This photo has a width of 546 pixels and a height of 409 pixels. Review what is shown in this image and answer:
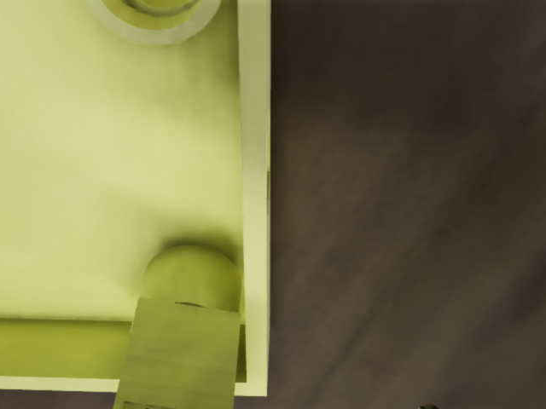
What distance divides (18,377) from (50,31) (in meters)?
0.111

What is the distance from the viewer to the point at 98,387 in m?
0.250

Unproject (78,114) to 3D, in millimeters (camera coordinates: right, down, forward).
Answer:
(-54, -25, 219)

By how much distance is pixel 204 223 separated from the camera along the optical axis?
241 millimetres

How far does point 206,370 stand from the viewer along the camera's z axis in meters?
0.209

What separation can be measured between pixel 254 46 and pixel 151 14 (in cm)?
2.6

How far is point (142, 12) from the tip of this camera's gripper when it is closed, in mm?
94

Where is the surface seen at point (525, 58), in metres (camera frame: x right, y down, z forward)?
(0.067, -0.039, 0.210)

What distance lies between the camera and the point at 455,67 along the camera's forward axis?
21.2cm

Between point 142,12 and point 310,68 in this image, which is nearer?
point 142,12

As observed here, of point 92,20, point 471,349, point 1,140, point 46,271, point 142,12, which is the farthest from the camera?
point 471,349

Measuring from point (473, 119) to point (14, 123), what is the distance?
0.424ft

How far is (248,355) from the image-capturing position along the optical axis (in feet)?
0.784

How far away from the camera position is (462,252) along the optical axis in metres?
0.251

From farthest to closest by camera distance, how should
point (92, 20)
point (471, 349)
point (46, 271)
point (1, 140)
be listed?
point (471, 349)
point (46, 271)
point (1, 140)
point (92, 20)

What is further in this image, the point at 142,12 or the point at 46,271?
the point at 46,271

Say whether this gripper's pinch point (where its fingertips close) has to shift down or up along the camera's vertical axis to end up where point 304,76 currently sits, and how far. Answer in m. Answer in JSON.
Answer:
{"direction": "up", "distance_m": 0.070}

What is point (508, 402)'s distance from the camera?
0.967ft

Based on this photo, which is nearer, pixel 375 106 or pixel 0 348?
pixel 375 106

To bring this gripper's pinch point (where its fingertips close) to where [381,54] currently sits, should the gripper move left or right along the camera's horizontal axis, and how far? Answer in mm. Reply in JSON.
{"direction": "right", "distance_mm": 27}

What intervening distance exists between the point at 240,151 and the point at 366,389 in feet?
0.385

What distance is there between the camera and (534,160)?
0.229 metres

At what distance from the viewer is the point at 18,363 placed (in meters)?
0.253

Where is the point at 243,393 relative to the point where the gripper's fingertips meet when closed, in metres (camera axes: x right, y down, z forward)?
(-0.012, 0.025, 0.108)

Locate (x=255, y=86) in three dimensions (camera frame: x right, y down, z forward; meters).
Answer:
(-0.004, -0.028, 0.183)

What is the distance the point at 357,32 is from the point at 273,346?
123mm

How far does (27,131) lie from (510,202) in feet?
0.472
